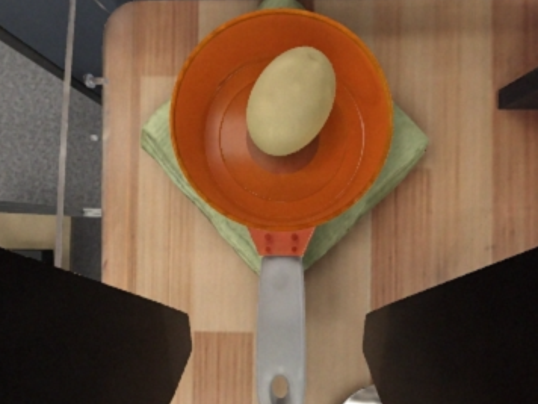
Give your best guess for how wide the yellow potato is. Report lengths in inches. Tell me briefly.
The yellow potato: about 1.3 inches.
please estimate depth for the yellow potato
Report lengths in inches. Tell me briefly.
About 4.3 inches.
